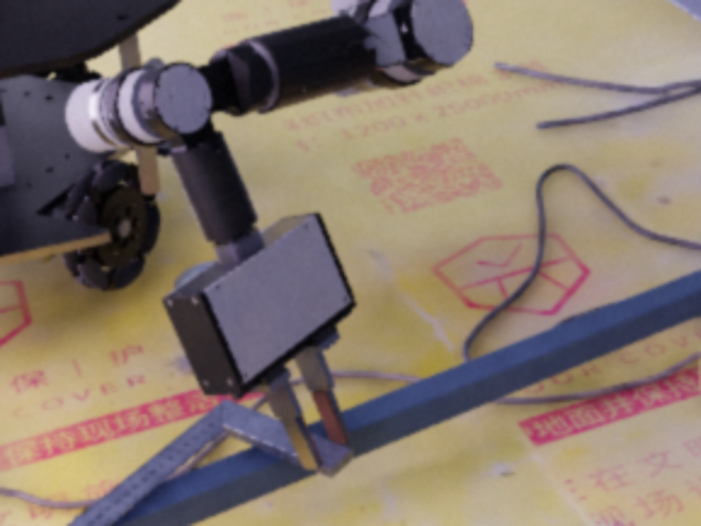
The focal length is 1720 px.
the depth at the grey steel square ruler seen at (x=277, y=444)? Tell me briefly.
Maybe 1.38 meters.
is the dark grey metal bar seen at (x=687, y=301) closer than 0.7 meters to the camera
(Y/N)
N.
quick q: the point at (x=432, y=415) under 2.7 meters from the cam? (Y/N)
Y.
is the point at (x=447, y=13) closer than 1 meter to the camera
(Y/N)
N.
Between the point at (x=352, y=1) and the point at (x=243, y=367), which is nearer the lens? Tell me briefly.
The point at (x=243, y=367), I think.
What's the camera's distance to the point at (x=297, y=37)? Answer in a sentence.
I'd say 1.39 meters.
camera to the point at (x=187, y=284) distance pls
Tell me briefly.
Roughly 1.29 meters from the viewpoint.
